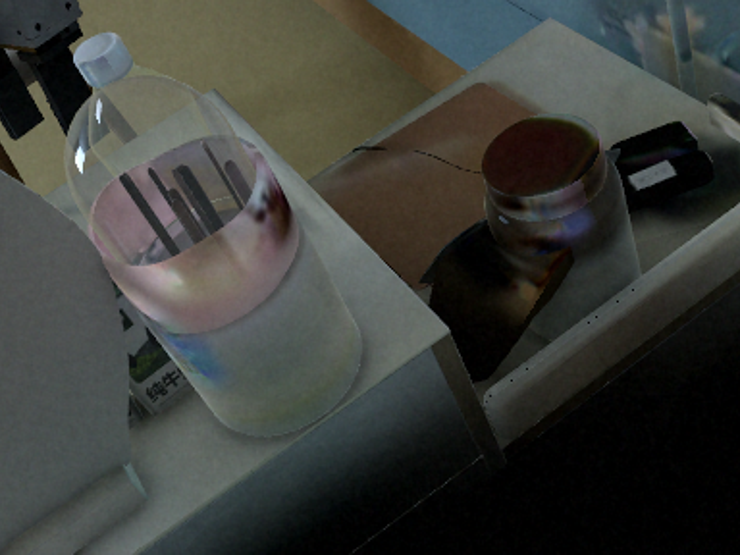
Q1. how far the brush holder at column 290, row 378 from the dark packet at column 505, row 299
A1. 8.1 inches.

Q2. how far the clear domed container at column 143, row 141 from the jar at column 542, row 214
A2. 12.4 inches.

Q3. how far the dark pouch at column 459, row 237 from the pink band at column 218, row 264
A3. 12.0 inches.

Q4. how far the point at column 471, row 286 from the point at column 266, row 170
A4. 10.2 inches.

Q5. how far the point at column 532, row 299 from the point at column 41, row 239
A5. 14.1 inches.

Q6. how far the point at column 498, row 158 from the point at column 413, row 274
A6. 8.1 inches.

